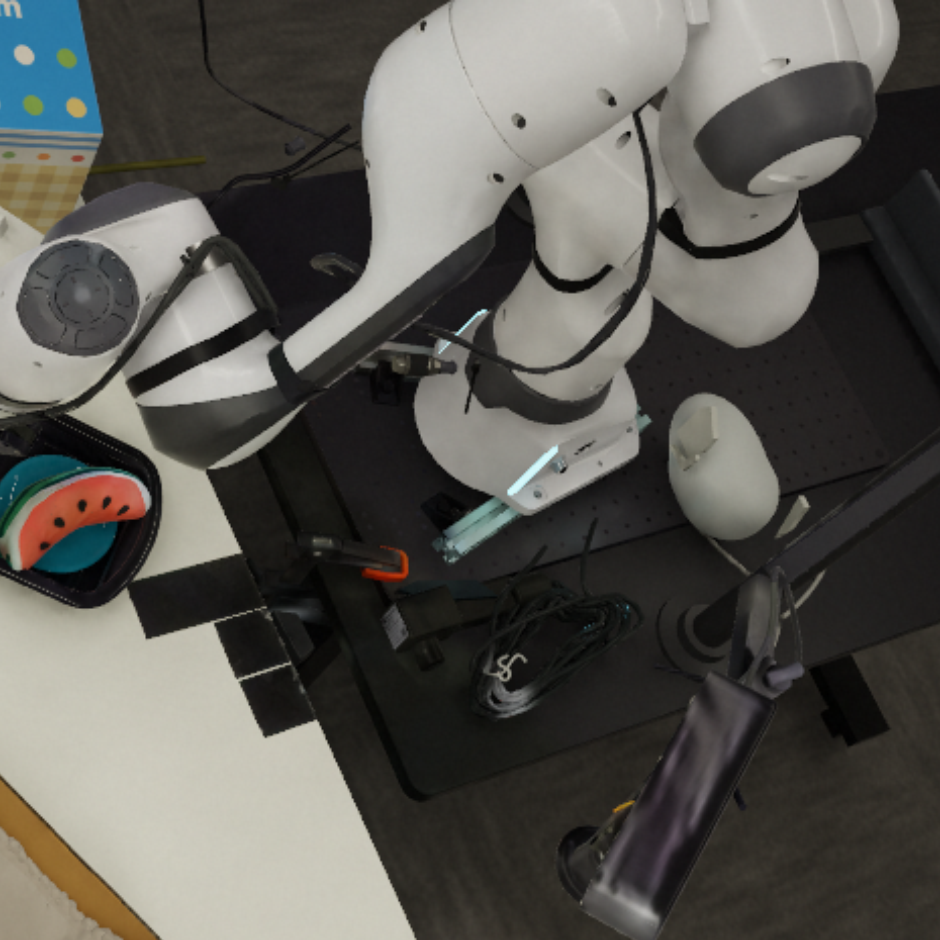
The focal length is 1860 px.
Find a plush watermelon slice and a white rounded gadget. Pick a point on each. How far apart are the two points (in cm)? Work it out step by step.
Plush watermelon slice: pixel (47, 522), depth ≈ 141.1 cm
White rounded gadget: pixel (738, 478), depth ≈ 167.2 cm
Gap across the image ≈ 58.0 cm
Depth gap = 167.2 − 141.1 = 26.1 cm
Distance = √(gap across the image² + depth gap²) = √(58.0² + 26.1²) = 63.6 cm
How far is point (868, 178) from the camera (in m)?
2.092
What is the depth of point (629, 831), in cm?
99.2
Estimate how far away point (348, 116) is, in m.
2.841
